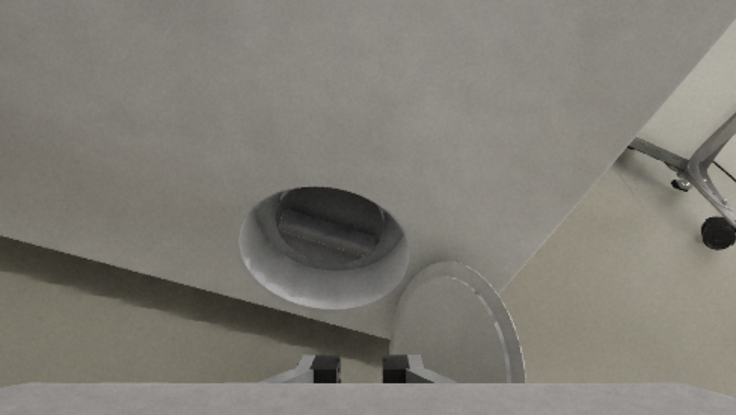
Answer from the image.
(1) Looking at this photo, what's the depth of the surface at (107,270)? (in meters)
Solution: About 0.308 m
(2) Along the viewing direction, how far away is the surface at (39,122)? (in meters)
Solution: About 0.212 m
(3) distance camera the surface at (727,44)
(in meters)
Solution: About 0.734 m
